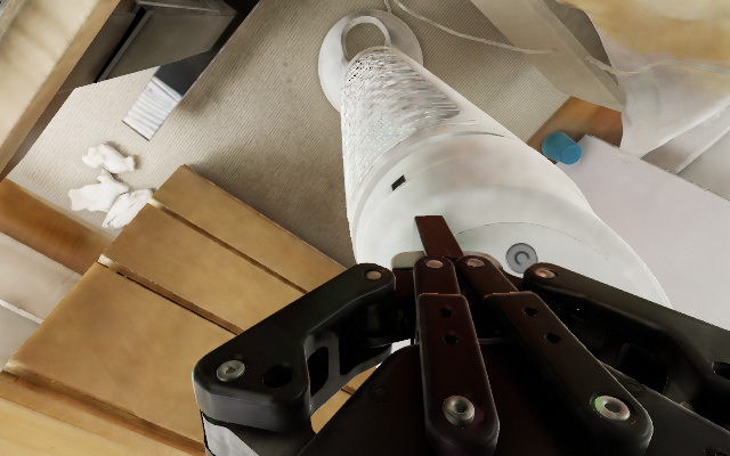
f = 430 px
[request] Depth estimate for the tissue at (88,196), please. I need it in metres.
[reply] approximately 1.091 m
[request] distance from camera to the dresser drawer at (96,357)? I need it in metres.
[reply] approximately 0.530 m
[request] Camera-to-blue cup at (558,144) range? I need it in metres.
[reply] approximately 1.078 m
[request] I'd like the distance from the camera to the point at (518,220). I need it in metres.
[reply] approximately 0.166 m
[request] Would the point at (171,159) be more than 0.6 m from the camera in this shot? (Y/N)
[reply] Y
